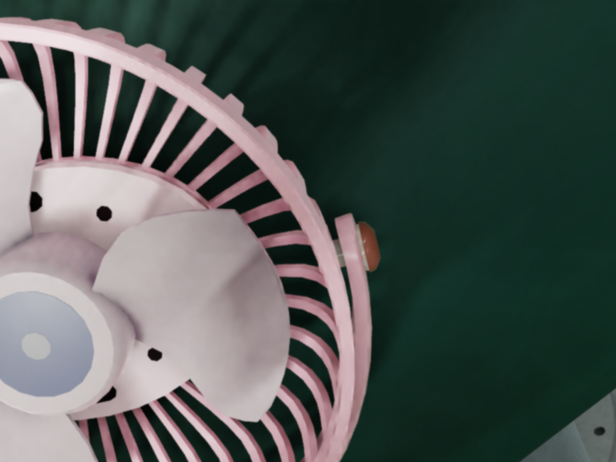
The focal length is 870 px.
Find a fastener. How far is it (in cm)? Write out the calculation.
Pixel: (374, 258)
Edge pixels: (363, 221), (374, 269)
Apparent size = sqrt((374 - 363)**2 + (269 - 221)**2) = 49 px
Actual size ~ 1.2 cm
Depth = focal length * actual size / apparent size = 870 * 1.2 / 49 = 21.3 cm
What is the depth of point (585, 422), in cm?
72.4
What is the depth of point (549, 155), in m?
0.235
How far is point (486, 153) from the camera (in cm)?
23.7
